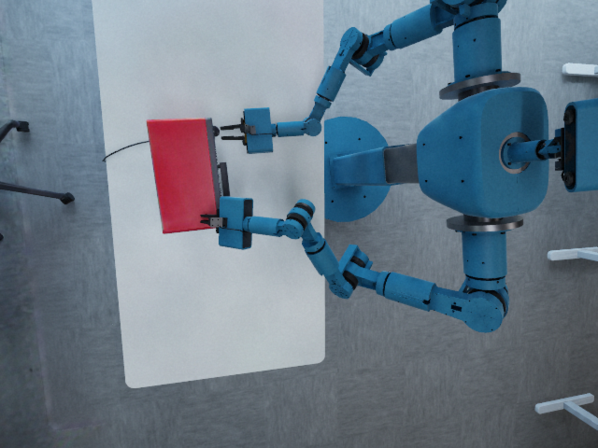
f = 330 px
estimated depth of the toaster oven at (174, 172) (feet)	3.1
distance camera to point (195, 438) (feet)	6.7
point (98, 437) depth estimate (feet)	6.3
